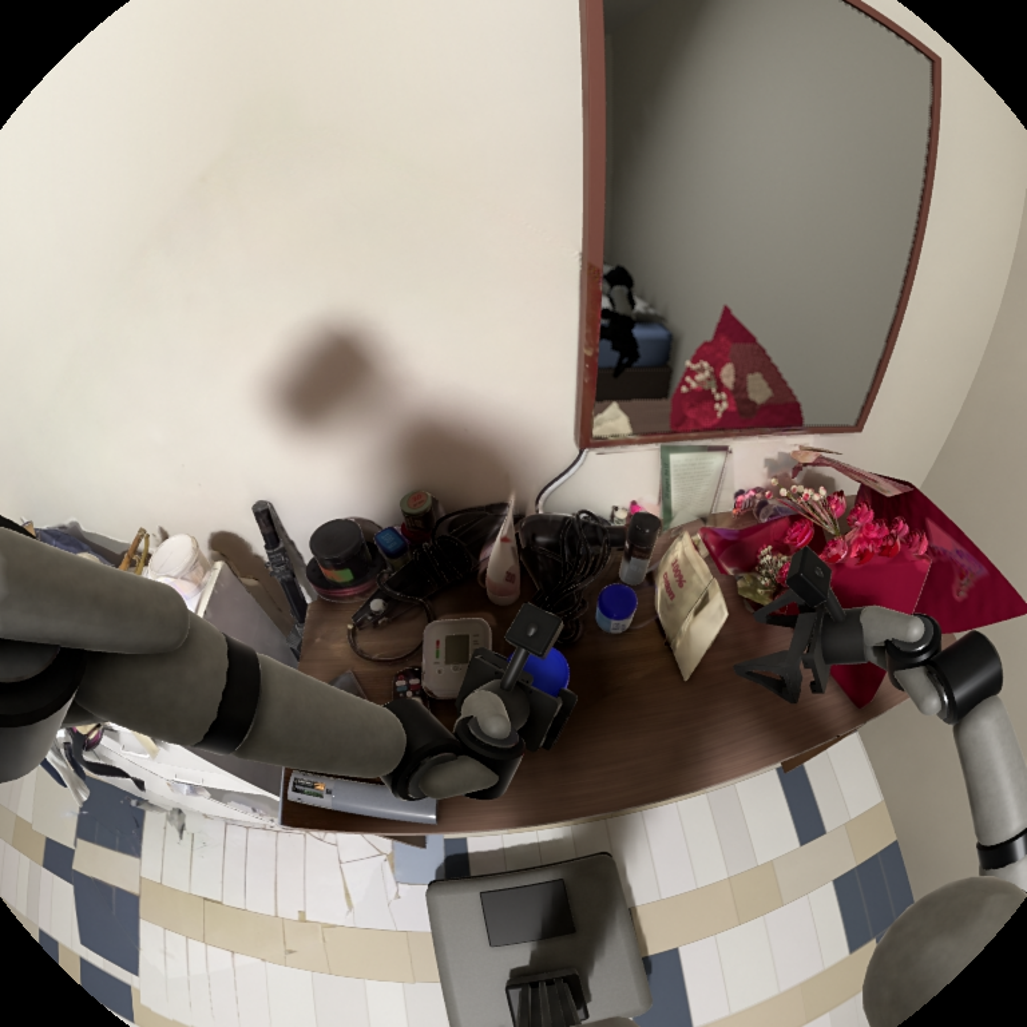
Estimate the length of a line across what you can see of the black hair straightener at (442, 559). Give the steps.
Actual size ~ 21.6 cm
Opposite edges: (406, 596), (499, 502)
Size in the image = sqrt((499 - 406)**2 + (596 - 502)**2) = 132 px
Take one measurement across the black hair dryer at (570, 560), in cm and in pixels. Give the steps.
Actual size ~ 12.3 cm
Opposite edges: (522, 562), (597, 559)
Size in the image = sqrt((597 - 522)**2 + (562 - 559)**2) = 75 px
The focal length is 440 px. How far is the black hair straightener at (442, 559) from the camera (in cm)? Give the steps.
Depth = focal length * actual size / size in the image = 440 * 21.6 / 132 = 72.0 cm
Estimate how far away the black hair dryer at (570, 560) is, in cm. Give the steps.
Depth = focal length * actual size / size in the image = 440 * 12.3 / 75 = 72.2 cm
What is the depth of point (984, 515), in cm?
64.8
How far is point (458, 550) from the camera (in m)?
0.709
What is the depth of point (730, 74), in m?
0.283
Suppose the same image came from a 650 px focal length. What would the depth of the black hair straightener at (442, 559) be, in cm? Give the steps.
Depth = focal length * actual size / size in the image = 650 * 21.6 / 132 = 106.4 cm
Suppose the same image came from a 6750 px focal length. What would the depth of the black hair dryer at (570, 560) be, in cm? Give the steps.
Depth = focal length * actual size / size in the image = 6750 * 12.3 / 75 = 1107.0 cm
